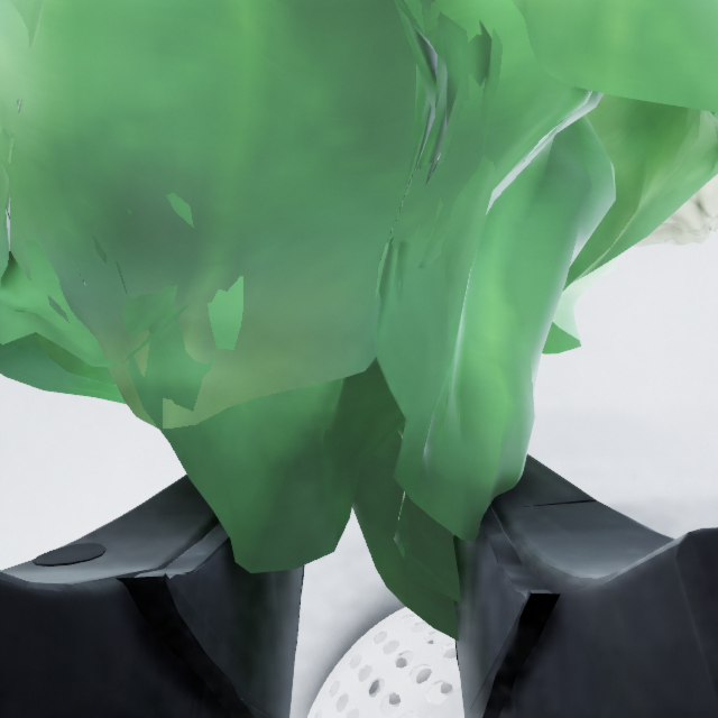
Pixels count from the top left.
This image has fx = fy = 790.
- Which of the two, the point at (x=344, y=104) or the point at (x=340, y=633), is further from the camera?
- the point at (x=340, y=633)
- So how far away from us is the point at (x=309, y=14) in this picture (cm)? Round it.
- 7 cm
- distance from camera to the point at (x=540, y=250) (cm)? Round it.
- 9 cm
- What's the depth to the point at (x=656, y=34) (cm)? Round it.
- 7 cm
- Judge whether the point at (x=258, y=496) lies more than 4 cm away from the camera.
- yep
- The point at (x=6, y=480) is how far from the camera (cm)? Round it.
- 22 cm
